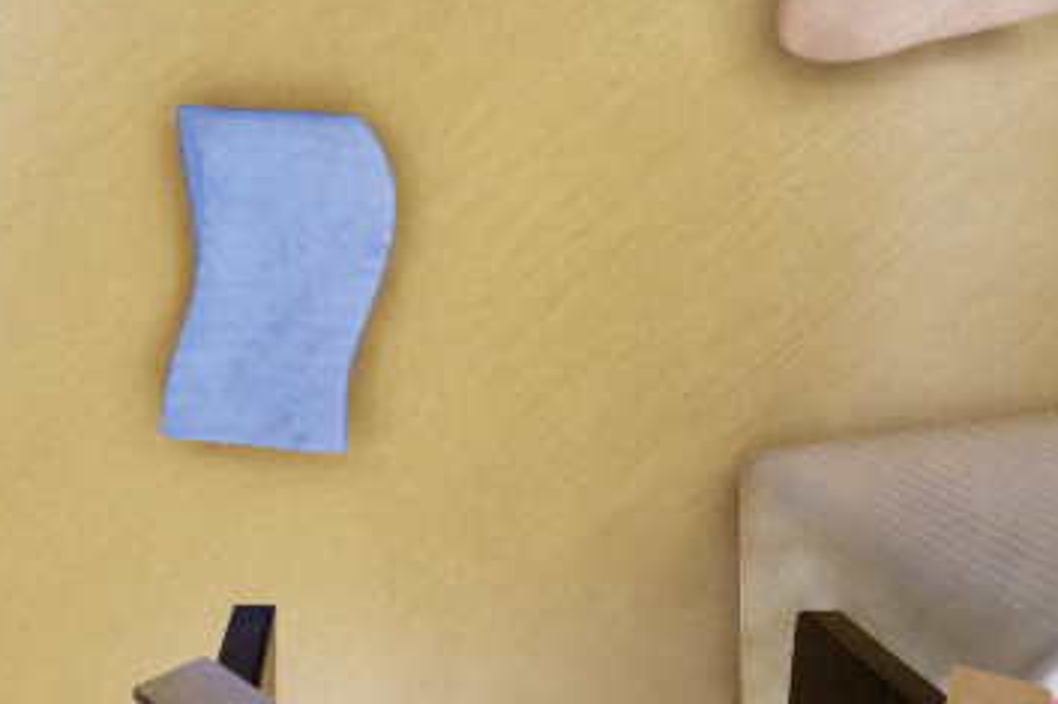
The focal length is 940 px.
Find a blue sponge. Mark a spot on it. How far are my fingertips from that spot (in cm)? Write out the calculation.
Where the fingertips would meet: pixel (523, 630), depth ≈ 16.8 cm
Blue sponge: pixel (289, 208), depth ≈ 29.5 cm
Ahead = object depth − fingertip depth = 29.5 − 16.8 = 12.7 cm
Right of the fingertips ≈ -5.6 cm
Down from the fingertips ≈ -9.7 cm
Total distance = √(ahead² + right² + down²) = √(12.7² + (-5.6)² + (-9.7)²) = 16.9 cm
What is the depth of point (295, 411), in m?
0.302
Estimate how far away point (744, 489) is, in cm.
33.1
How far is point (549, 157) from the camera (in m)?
0.312
